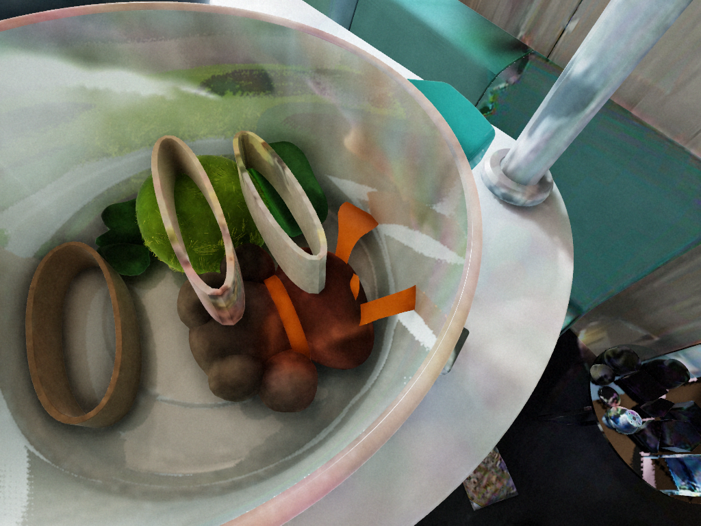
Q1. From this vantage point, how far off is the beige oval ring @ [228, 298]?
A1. 64 mm

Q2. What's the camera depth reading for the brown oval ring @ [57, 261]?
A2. 99 mm

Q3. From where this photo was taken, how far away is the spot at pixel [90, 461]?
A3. 80 mm

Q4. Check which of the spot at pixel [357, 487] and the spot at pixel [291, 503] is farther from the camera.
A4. the spot at pixel [357, 487]

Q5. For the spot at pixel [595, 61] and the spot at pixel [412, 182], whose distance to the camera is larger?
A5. the spot at pixel [595, 61]

